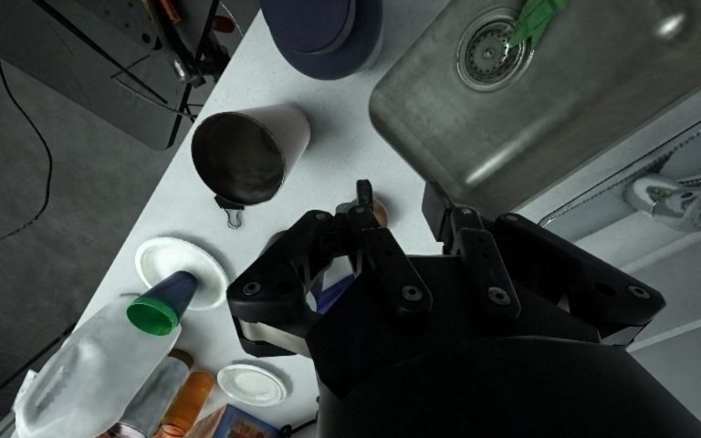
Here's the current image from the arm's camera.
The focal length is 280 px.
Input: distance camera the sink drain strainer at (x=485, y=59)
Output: ~46.3 centimeters
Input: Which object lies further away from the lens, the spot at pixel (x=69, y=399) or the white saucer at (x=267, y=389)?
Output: the white saucer at (x=267, y=389)
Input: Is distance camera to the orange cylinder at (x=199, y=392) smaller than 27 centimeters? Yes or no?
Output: no
